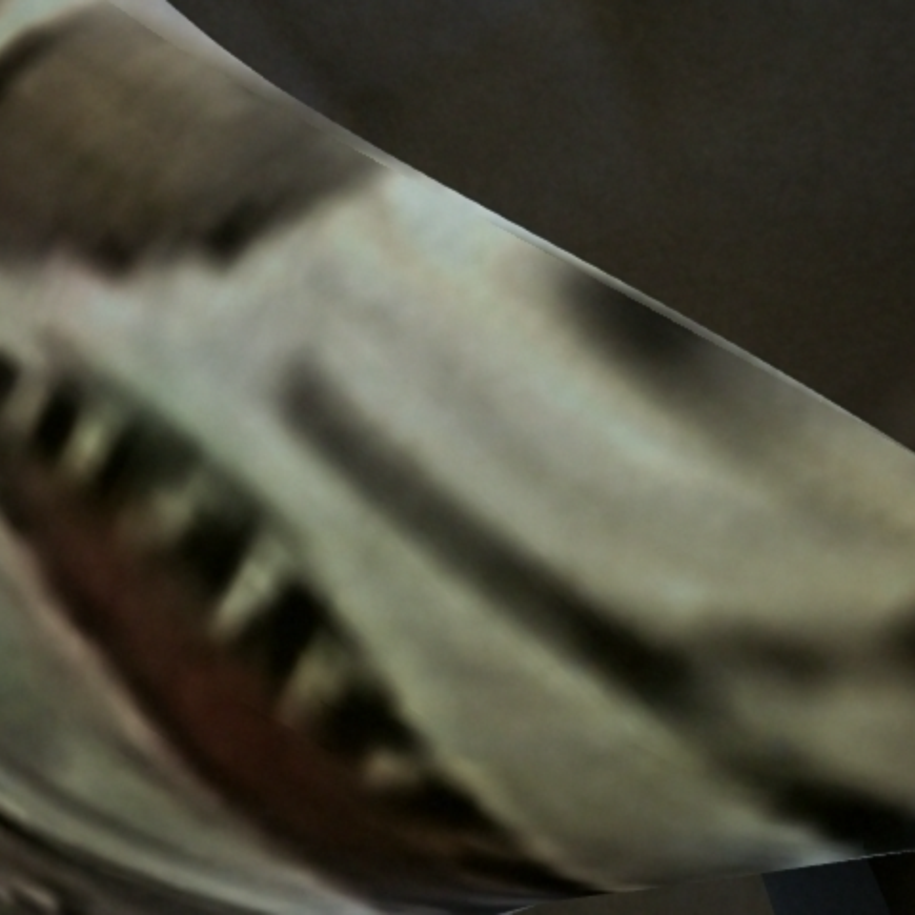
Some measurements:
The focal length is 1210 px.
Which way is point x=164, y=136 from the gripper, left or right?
I'd say left.
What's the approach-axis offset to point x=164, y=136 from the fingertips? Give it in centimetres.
Roughly 2.8 centimetres.
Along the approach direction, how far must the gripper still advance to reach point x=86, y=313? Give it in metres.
0.017 metres in the pointing direction.
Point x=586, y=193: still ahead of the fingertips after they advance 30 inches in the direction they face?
no
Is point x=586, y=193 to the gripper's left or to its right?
That's right.
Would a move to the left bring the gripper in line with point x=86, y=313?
yes
